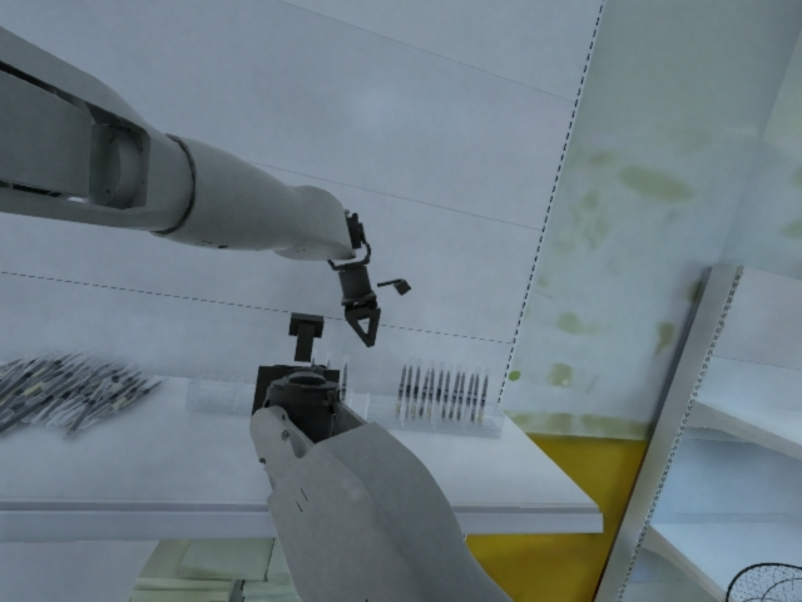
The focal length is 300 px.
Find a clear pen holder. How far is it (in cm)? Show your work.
Position in the image: (459, 430)
Opposite edges: (364, 408), (503, 423)
Size in the image = sqrt((503 - 364)^2 + (423 - 408)^2) = 140 px
Physical size: about 31.0 cm
Distance from the camera = focal length * physical size / size in the image = 300 * 31.0 / 140 = 66.4 cm
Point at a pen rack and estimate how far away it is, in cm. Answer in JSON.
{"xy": [196, 393], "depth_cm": 58.2}
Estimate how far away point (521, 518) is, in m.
0.463
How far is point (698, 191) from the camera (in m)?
0.946
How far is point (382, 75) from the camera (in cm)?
63.2
